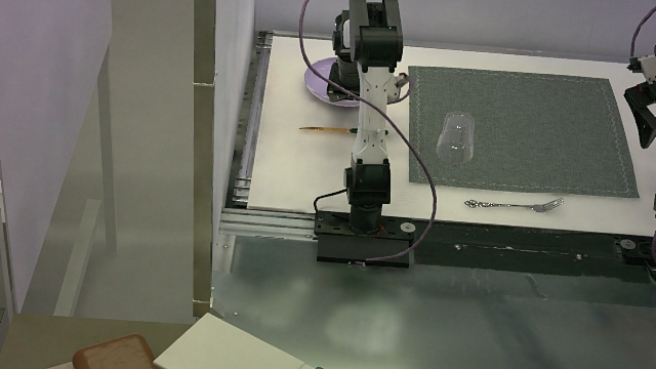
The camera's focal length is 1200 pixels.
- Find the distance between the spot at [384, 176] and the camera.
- ~2.31 metres
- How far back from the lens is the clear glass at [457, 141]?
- ~2.58 metres
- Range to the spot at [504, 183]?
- ~2.56 metres
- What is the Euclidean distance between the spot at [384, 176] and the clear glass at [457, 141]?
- ~0.33 metres
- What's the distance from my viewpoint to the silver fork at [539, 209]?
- ~2.50 metres
